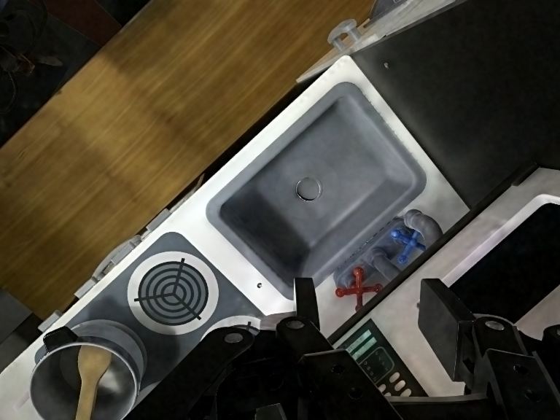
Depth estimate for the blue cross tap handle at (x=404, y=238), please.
51 centimeters

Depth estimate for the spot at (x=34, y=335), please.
116 centimeters

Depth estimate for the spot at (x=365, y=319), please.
36 centimeters

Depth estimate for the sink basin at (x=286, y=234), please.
63 centimeters

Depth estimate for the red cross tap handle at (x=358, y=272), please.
51 centimeters

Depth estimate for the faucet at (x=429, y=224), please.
42 centimeters

